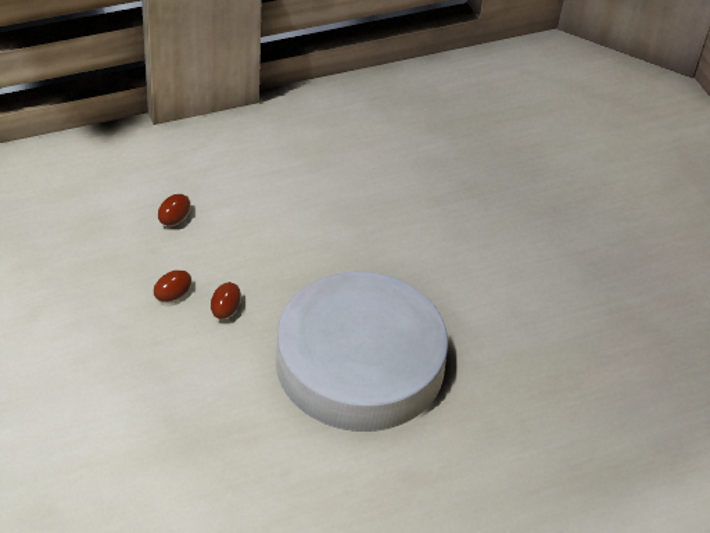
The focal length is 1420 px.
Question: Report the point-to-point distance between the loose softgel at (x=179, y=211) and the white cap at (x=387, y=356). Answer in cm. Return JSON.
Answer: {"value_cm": 7.0}

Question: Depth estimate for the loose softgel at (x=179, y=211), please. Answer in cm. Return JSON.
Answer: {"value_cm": 35.6}

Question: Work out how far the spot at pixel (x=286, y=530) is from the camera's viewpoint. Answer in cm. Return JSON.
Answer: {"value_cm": 30.3}

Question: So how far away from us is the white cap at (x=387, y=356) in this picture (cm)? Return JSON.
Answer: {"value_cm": 32.4}

